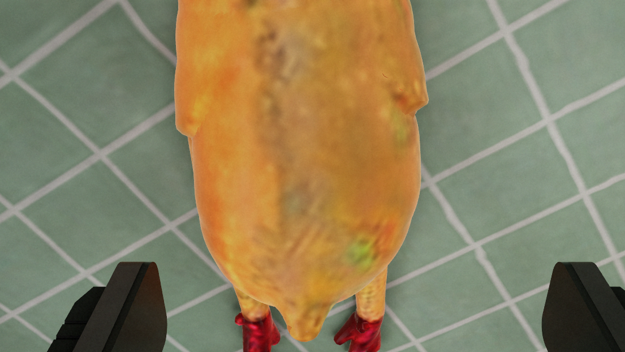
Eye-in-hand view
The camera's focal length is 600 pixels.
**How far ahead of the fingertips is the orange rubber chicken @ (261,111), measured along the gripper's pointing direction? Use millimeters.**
27

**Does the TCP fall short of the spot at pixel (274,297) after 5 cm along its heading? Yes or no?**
no

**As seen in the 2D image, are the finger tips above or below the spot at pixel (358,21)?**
below

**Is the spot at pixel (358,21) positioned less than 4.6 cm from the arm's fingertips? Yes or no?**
no

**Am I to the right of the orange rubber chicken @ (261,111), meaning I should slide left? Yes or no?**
yes

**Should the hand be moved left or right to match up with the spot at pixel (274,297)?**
left

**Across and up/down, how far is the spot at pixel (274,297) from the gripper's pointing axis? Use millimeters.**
22 left, then 24 down

